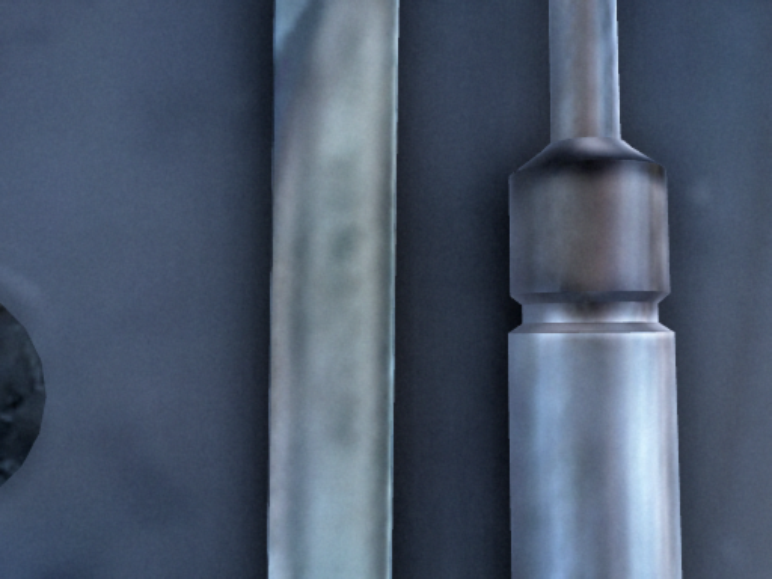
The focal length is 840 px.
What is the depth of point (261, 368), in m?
0.091
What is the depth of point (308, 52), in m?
0.087
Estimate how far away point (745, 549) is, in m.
0.092
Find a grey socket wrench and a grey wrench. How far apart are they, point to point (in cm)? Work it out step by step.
Grey socket wrench: at (599, 234), depth ≈ 7.7 cm
Grey wrench: at (332, 293), depth ≈ 8.5 cm
Difference across the image ≈ 2.6 cm
Depth difference = 8.5 - 7.7 = 0.8 cm
Straight-line distance = √(difference across the image² + depth difference²) = √(2.6² + 0.8²) = 2.7 cm
